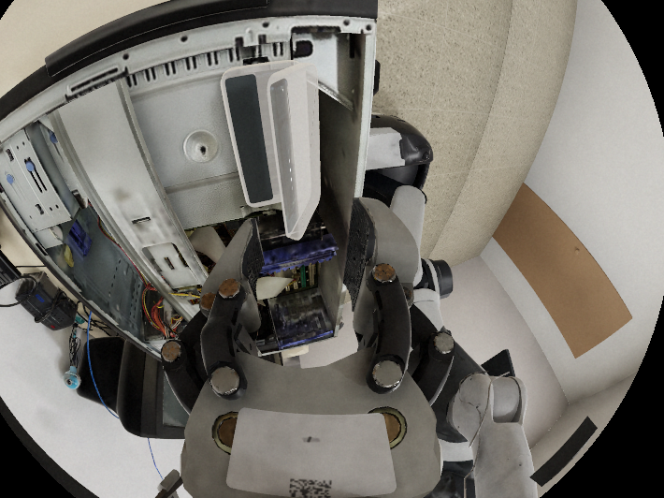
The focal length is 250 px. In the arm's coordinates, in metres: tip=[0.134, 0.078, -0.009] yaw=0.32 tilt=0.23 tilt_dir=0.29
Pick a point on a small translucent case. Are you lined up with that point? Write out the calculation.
Small translucent case: at (286, 151)
Going straight down, the gripper lands at: (288, 180)
Error right in the picture: about 0.000 m
Error up in the picture: about 0.021 m
Picture right, in the arm's axes = (cos(yaw), sin(yaw)) = (cos(0.32), sin(0.32)) = (0.949, 0.315)
Picture up, in the arm's axes = (-sin(yaw), cos(yaw)) = (-0.315, 0.949)
Move = error right * picture right + error up * picture up = 0.000 * (0.949, 0.315) + 0.021 * (-0.315, 0.949) = (-0.007, 0.020) m
New position = tip + move = (0.134, 0.078) + (-0.007, 0.020) = (0.127, 0.098) m
Length of the move = sqrt((-0.007)^2 + 0.020^2) = 0.021 m
Lined up (within 0.02 m)? 0.021 >= 0.02, so no
